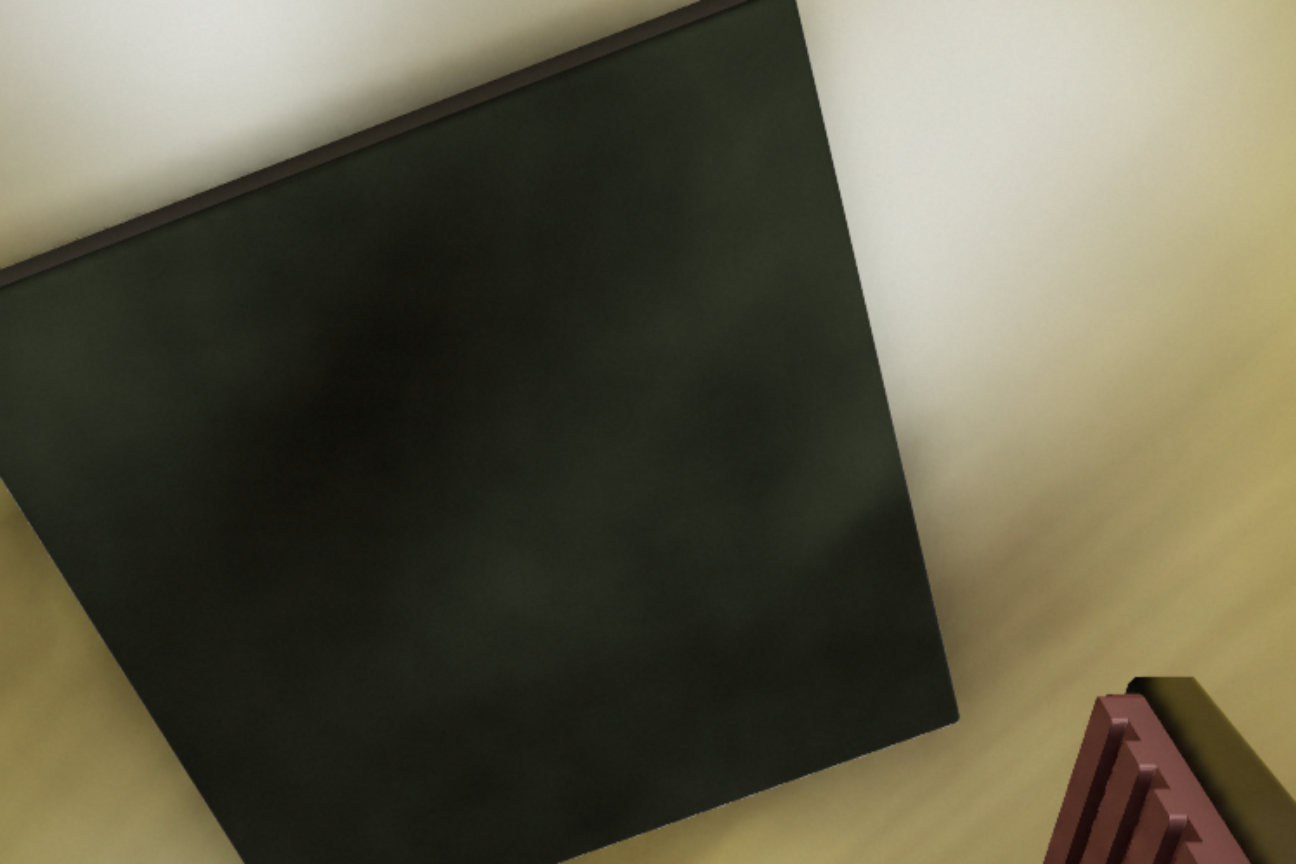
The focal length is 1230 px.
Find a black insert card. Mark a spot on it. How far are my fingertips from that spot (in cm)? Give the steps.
Where the fingertips would meet: at (507, 669), depth ~ 9.8 cm
Black insert card: at (544, 454), depth ~ 11.2 cm
Forward = object depth - fingertip depth = 11.2 - 9.8 = 1.4 cm
Right of the fingertips ~ 0.3 cm
Down from the fingertips ~ -1.7 cm
Total distance = sqrt(forward**2 + right**2 + down**2) = sqrt(1.4**2 + 0.3**2 + (-1.7)**2) = 2.2 cm
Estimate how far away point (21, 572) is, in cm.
12.1
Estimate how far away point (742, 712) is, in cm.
12.8
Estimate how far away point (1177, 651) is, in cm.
14.3
